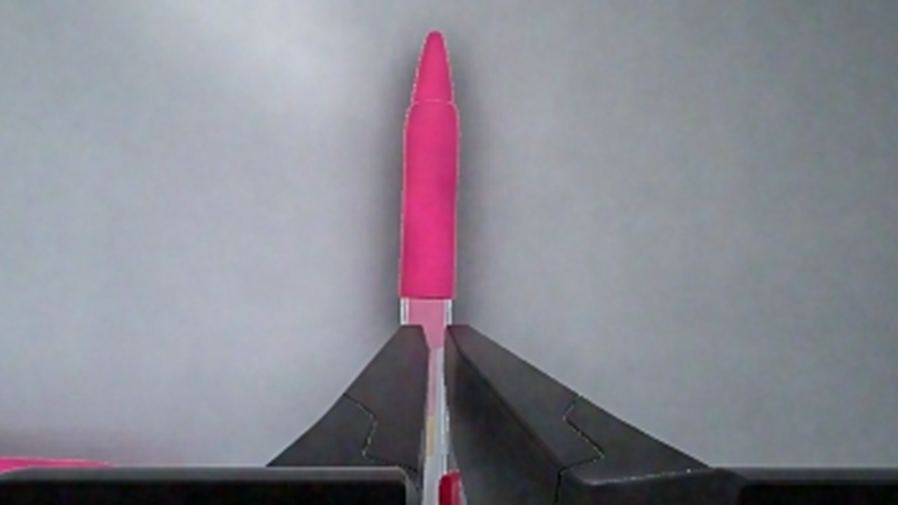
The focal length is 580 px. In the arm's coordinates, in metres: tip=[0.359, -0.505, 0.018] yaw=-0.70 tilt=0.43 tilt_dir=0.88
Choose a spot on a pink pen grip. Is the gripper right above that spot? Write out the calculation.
Pink pen grip: at (422, 282)
Going straight down, the gripper lands at: (425, 348)
Error right in the picture ≈ 0.000 m
Error up in the picture ≈ 0.013 m
Picture right, in the arm's axes = (cos(yaw), sin(yaw)) = (cos(-0.70), sin(-0.70)) = (0.765, -0.644)
Picture up, in the arm's axes = (-sin(yaw), cos(yaw)) = (0.644, 0.765)
Move = error right × picture right + error up × picture up = 0.000 × (0.765, -0.644) + 0.013 × (0.644, 0.765) = (0.008, 0.010) m
Target = tip + move = (0.359, -0.505) + (0.008, 0.010) = (0.367, -0.495) m
Length of the move = √(0.008² + 0.010²) = 0.013 m
Lined up (within 0.02 m)? 0.013 < 0.02, so yes
